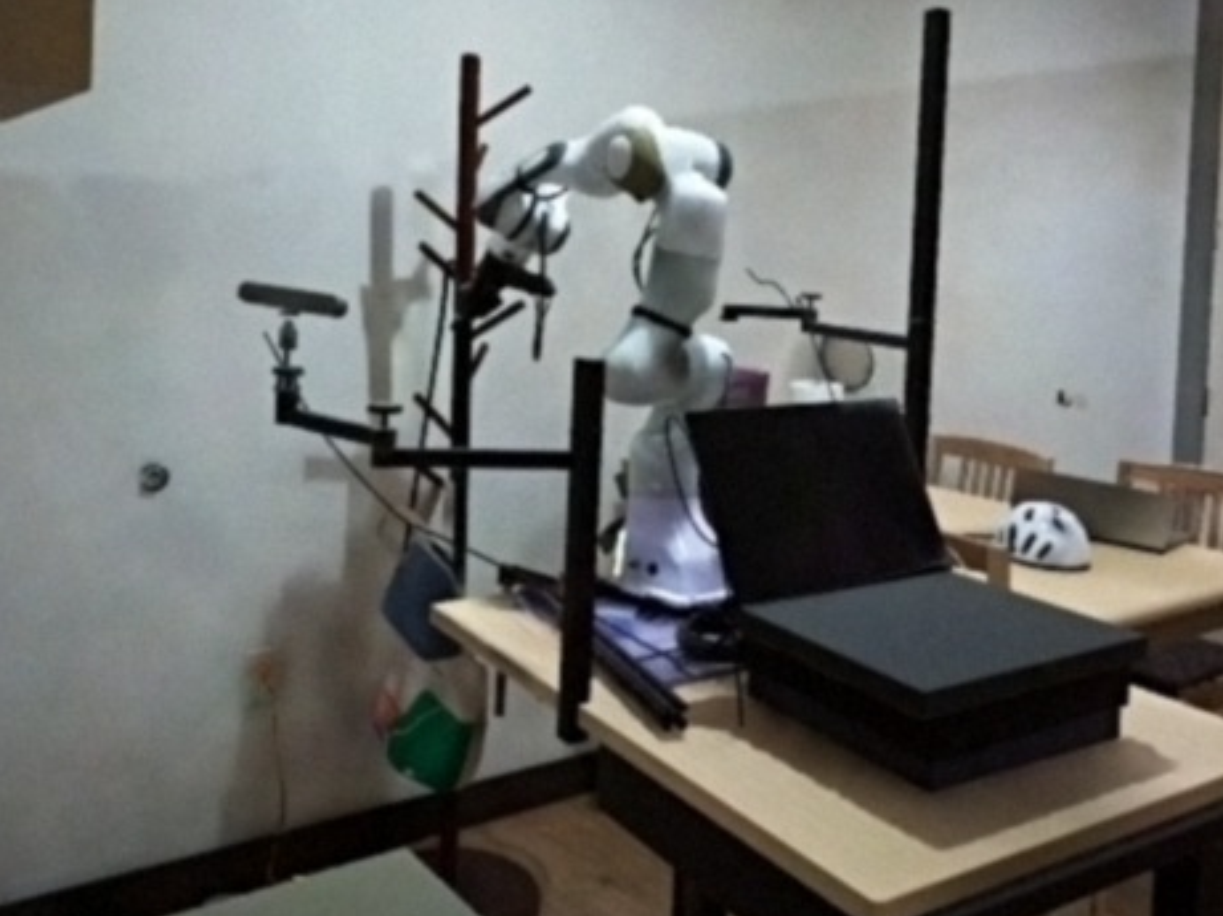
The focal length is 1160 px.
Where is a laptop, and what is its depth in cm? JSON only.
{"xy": [826, 532], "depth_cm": 148.4}
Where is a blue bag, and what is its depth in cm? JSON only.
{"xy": [412, 577], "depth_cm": 226.9}
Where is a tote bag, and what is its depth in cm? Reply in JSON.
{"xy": [447, 752], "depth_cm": 224.2}
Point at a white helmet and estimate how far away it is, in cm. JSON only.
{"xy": [1059, 548], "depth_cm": 237.1}
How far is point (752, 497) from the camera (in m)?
1.450
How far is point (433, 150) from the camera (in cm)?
263.3
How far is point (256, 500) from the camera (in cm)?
242.4
